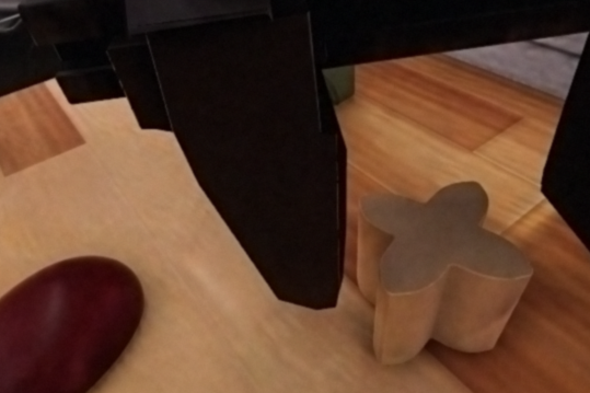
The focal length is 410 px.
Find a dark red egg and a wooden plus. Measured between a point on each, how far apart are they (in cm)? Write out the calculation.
Dark red egg: at (24, 376), depth ≈ 7.7 cm
Wooden plus: at (467, 267), depth ≈ 6.7 cm
Gap in the image plane ≈ 8.2 cm
Depth gap = 7.7 − 6.7 = 1.0 cm
Total distance = √(gap in the image plane² + depth gap²) = √(8.2² + 1.0²) = 8.3 cm
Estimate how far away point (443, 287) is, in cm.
7.2
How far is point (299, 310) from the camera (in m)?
0.094
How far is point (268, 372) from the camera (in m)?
0.085
